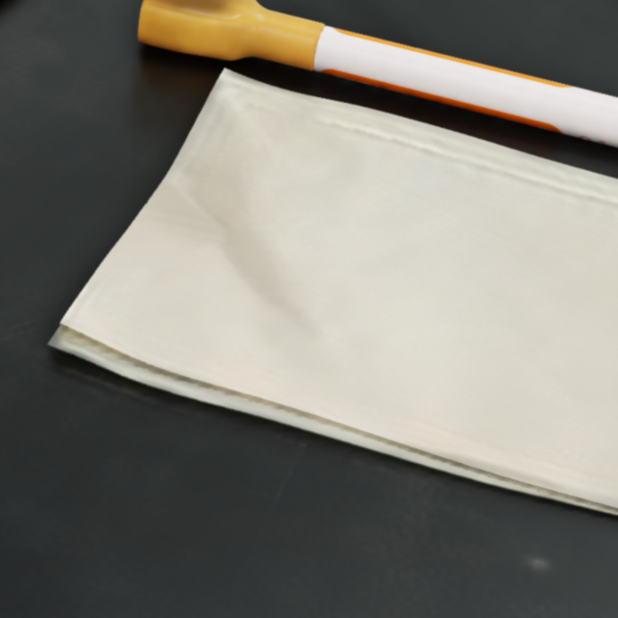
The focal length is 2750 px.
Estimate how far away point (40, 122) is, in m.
0.581
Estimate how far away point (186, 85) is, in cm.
59.8
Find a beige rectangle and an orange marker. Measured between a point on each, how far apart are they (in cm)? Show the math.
Beige rectangle: at (445, 275), depth ≈ 54.4 cm
Orange marker: at (404, 71), depth ≈ 59.4 cm
Difference across the image ≈ 4.4 cm
Depth difference = 59.4 − 54.4 = 5.0 cm
Straight-line distance = √(difference across the image² + depth difference²) = √(4.4² + 5.0²) = 6.7 cm
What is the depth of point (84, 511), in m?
0.482
